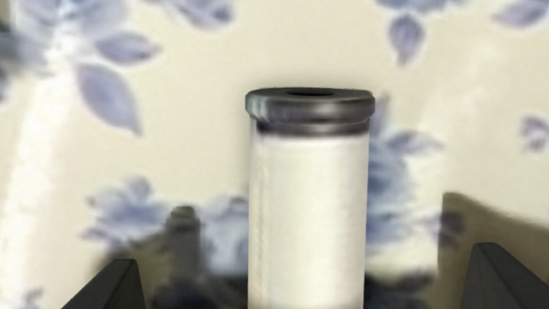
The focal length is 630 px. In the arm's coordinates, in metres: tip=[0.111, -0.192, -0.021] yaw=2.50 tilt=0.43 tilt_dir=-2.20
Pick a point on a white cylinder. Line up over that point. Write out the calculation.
White cylinder: pixel (309, 281)
Where the gripper would land: (302, 262)
Gap right in the picture: about 0.001 m
Gap up in the picture: about -0.003 m
Picture right, in the arm's axes = (cos(yaw), sin(yaw)) = (cos(2.50), sin(2.50)) = (-0.801, 0.598)
Picture up, in the arm's axes = (-sin(yaw), cos(yaw)) = (-0.598, -0.801)
Move = gap right * picture right + gap up * picture up = 0.001 * (-0.801, 0.598) + (-0.003) * (-0.598, -0.801) = (0.001, 0.003) m
Target = tip + move = (0.111, -0.192) + (0.001, 0.003) = (0.112, -0.189) m
Distance to move = sqrt(0.001^2 + 0.003^2) = 0.003 m
Lined up before the move (within 0.02 m)? 0.003 < 0.02, so yes
